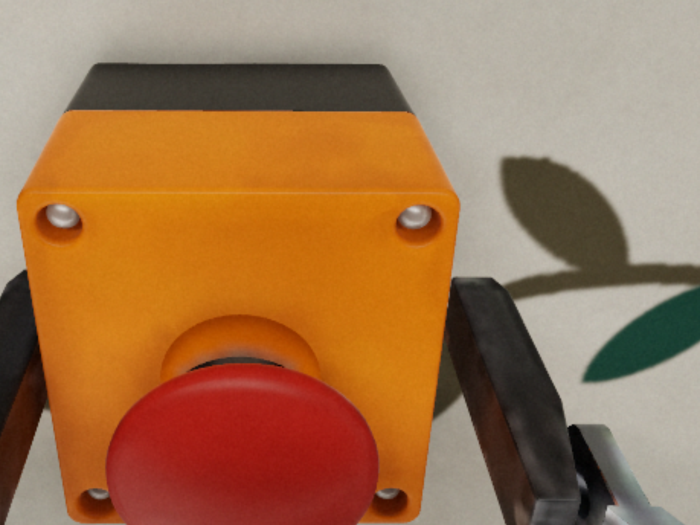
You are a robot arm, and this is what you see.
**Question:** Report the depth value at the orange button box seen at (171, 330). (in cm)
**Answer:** approximately 13.5cm

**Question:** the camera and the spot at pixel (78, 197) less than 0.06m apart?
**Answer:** no

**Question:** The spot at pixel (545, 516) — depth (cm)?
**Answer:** approximately 12.5cm

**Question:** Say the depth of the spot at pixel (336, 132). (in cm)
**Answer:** approximately 14.2cm

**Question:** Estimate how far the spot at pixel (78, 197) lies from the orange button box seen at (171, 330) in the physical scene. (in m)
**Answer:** approximately 0.030m

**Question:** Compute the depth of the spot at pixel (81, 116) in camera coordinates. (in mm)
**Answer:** approximately 140mm

